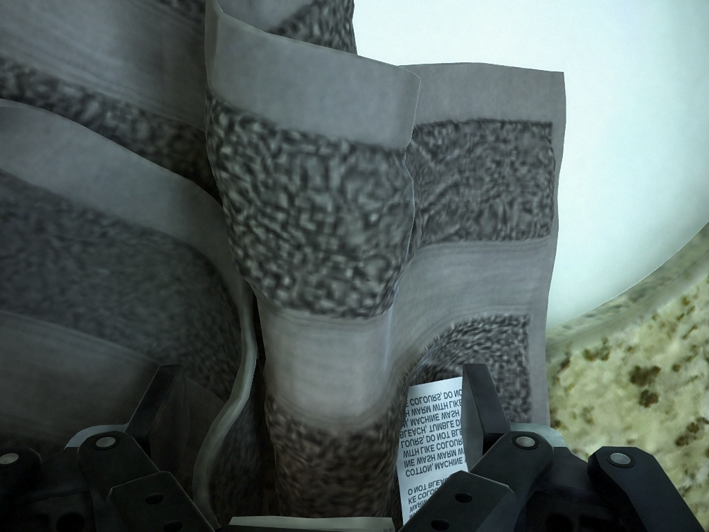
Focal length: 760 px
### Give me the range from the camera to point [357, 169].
6.1 inches

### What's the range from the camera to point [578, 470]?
6.3 inches

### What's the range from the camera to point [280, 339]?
6.8 inches

